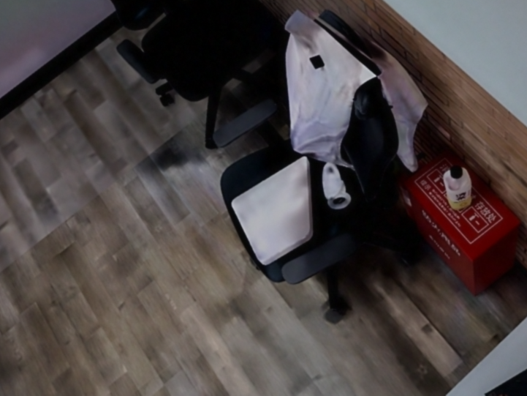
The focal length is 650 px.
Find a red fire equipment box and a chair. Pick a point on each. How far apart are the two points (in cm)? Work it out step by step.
Red fire equipment box: at (471, 255), depth ~ 208.6 cm
Chair: at (221, 45), depth ~ 271.5 cm
Offset in the image plane ~ 121.1 cm
Depth offset = 271.5 - 208.6 = 62.9 cm
Total distance = sqrt(offset in the image plane**2 + depth offset**2) = sqrt(121.1**2 + 62.9**2) = 136.5 cm
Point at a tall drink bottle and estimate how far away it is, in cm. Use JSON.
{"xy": [458, 198], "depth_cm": 205.0}
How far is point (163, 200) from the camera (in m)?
3.028
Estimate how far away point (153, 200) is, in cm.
303.9
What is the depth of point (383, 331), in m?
2.578
